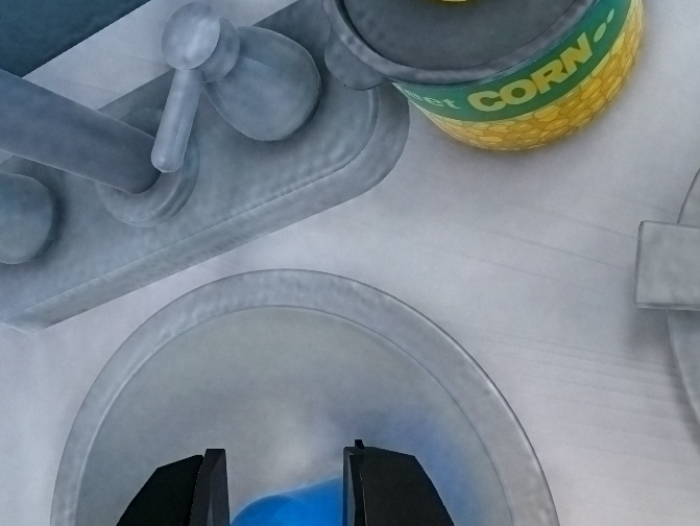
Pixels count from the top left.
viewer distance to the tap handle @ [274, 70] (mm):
195
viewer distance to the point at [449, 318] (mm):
209
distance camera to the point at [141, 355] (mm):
246
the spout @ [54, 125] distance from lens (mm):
188
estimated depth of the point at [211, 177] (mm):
228
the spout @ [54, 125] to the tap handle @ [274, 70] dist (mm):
56
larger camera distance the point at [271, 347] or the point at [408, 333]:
point at [271, 347]
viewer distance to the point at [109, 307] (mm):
256
